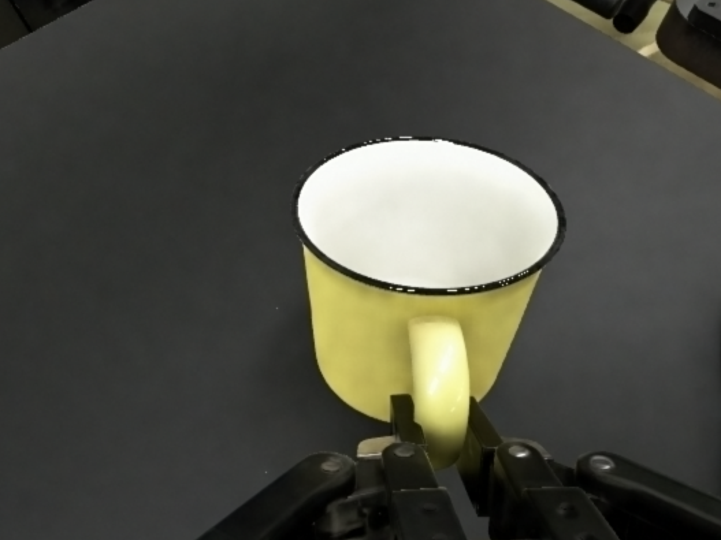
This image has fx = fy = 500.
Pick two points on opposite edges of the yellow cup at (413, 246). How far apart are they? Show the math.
Actual span ≈ 11.8 cm
Edge pixels: (340, 397), (464, 141)
Span in the image = √((464 − 340)² + (397 − 141)²) = 284 px
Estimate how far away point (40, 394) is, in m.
0.26
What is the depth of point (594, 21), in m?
1.42
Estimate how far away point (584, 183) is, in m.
0.30
